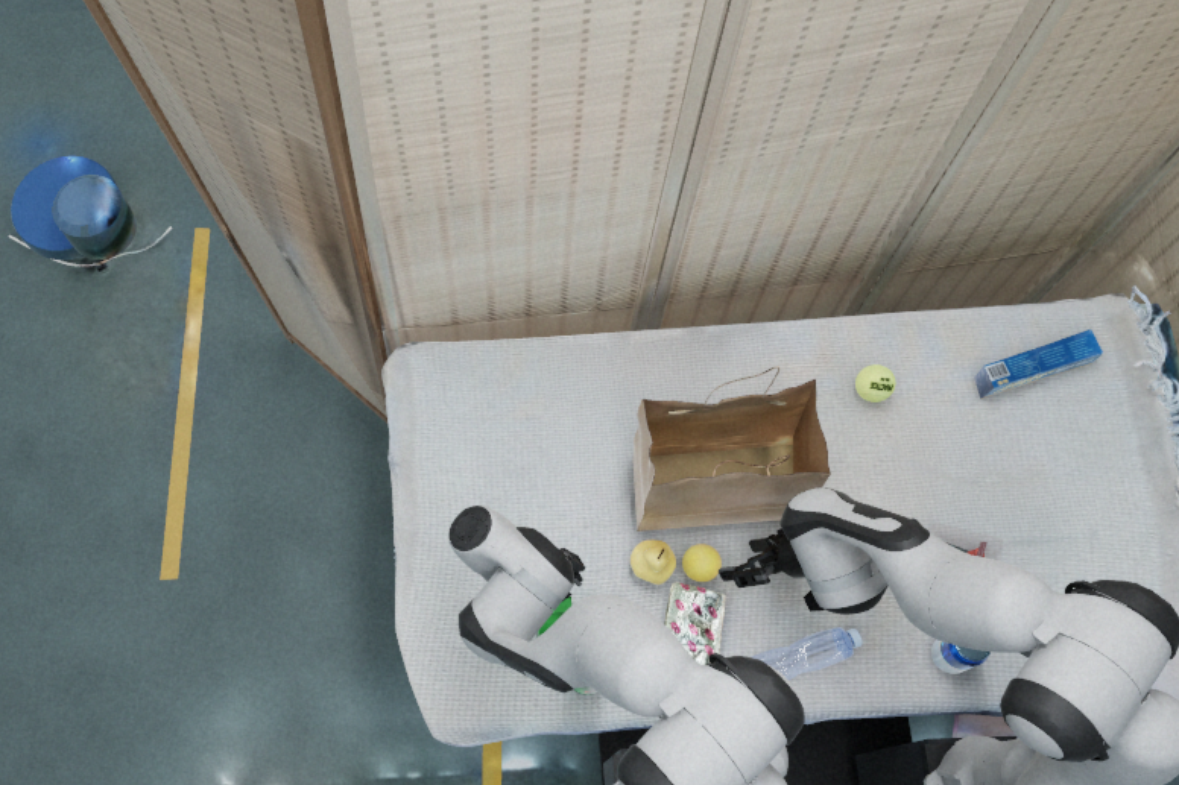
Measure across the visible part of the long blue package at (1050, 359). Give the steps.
Real size: about 21.5 cm
Opposite edges: (977, 385), (1098, 343)
Apparent size = sqrt((1098 - 977)^2 + (385 - 343)^2) = 128 px
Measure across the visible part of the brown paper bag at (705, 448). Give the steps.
Real size: about 30.7 cm
Opposite edges: (633, 454), (824, 439)
Apparent size = sqrt((824 - 633)^2 + (454 - 439)^2) = 192 px
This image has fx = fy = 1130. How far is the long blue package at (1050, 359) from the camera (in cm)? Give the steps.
Distance from the camera = focal length * real size / apparent size = 1130 * 21.5 / 128 = 189.8 cm
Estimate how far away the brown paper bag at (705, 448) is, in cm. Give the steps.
Distance from the camera = focal length * real size / apparent size = 1130 * 30.7 / 192 = 180.7 cm
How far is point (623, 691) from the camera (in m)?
1.216
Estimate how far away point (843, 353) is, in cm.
206.6
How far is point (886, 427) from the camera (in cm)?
201.6
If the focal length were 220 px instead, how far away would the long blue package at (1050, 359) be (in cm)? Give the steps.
Distance from the camera = focal length * real size / apparent size = 220 * 21.5 / 128 = 37.0 cm
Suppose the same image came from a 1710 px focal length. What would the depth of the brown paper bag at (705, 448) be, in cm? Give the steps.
Distance from the camera = focal length * real size / apparent size = 1710 * 30.7 / 192 = 273.4 cm
